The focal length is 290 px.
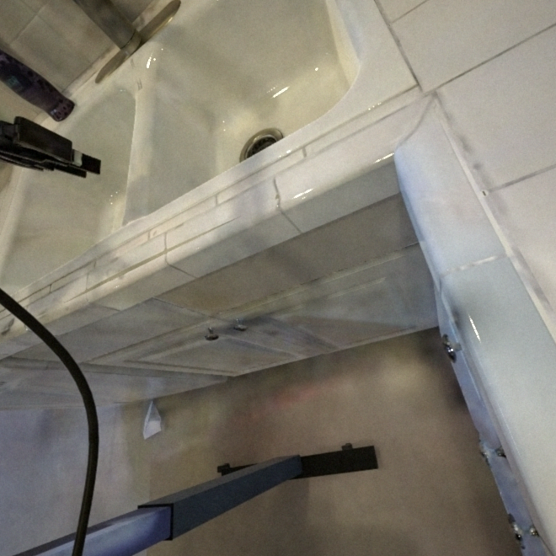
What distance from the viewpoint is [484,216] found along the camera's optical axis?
0.609ft

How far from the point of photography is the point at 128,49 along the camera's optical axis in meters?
0.63

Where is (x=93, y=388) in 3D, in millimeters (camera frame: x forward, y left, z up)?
(967, 608, -371)

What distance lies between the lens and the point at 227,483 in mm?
675

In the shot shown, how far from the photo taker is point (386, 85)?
268mm

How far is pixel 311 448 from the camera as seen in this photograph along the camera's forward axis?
1.04 metres

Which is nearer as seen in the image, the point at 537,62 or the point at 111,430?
the point at 537,62

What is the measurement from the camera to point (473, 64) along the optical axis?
0.754ft

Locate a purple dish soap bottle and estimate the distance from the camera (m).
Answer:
[26,83], 0.650 m

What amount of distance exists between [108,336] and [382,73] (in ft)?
2.03

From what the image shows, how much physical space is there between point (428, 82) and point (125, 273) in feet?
1.28

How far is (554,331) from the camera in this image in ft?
0.48

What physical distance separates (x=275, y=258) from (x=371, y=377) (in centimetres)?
82.4

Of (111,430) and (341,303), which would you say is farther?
(111,430)

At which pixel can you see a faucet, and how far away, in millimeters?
[104,6], 577 millimeters

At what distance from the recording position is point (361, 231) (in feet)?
1.19

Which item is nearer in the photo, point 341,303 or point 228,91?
point 341,303

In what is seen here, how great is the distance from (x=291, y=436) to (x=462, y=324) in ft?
3.62

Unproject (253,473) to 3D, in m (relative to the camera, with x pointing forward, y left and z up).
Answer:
(0.761, 0.063, -0.540)
